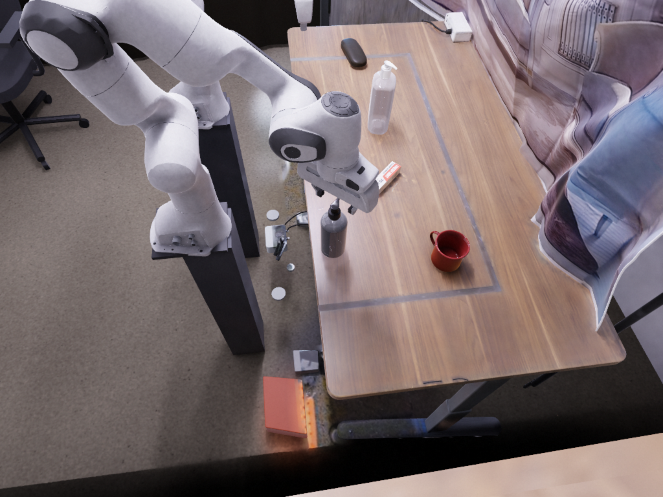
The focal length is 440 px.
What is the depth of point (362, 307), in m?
1.13
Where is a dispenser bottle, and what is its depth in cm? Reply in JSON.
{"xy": [381, 103], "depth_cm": 134.9}
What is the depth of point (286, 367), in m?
1.92
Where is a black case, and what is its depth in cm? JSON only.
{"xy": [354, 48], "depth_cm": 165.7}
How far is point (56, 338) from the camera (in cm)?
196.5
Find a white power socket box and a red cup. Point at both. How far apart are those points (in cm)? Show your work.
White power socket box: at (456, 29), depth ≈ 173.0 cm
Red cup: at (443, 259), depth ≈ 114.4 cm
Difference across the image ≈ 92.2 cm
Depth difference = 173.0 − 114.4 = 58.6 cm
Total distance = √(difference across the image² + depth difference²) = √(92.2² + 58.6²) = 109.2 cm
